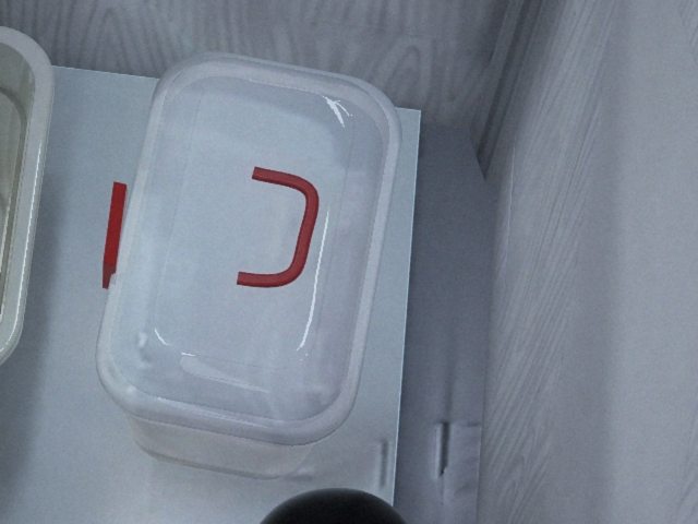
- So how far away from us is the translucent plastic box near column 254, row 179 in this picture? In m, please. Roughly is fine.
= 1.5
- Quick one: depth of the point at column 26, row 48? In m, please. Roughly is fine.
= 1.5
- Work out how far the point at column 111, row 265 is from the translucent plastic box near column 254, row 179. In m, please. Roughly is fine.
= 0.1
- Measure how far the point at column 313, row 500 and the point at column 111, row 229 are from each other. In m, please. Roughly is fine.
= 0.2
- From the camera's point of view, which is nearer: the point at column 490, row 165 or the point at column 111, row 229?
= point at column 111, row 229
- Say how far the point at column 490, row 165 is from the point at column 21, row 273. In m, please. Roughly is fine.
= 0.4
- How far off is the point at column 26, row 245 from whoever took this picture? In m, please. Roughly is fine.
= 1.4
